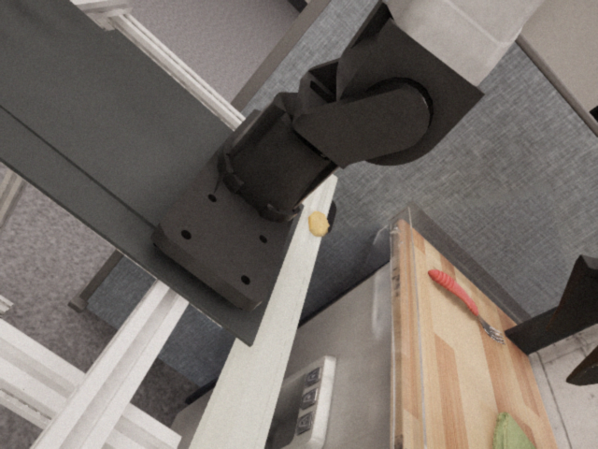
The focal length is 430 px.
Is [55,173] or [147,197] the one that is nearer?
[55,173]

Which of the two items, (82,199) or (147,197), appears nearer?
(82,199)

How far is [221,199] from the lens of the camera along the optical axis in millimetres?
261

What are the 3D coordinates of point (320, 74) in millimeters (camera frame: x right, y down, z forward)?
(15, -101, 287)

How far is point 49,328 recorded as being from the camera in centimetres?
77.5

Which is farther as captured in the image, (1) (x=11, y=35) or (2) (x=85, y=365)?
(2) (x=85, y=365)

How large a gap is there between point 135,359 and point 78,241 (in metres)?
0.83

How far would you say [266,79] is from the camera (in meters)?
0.54

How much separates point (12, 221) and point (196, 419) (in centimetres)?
53.9

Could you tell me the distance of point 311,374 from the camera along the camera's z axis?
0.48 metres

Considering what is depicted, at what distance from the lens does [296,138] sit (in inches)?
9.75

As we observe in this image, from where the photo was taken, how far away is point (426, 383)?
0.36 m

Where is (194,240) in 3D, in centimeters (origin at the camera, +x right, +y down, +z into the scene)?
(-5.5, 0.9, 22.4)

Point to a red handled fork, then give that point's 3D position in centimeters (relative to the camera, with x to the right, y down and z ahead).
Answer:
(446, 280), at (17.3, 6.5, 50.0)

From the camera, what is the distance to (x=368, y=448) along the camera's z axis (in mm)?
350

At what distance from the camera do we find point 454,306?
1.661ft

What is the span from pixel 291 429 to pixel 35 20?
0.47m

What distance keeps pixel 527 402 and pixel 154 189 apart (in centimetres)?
46.8
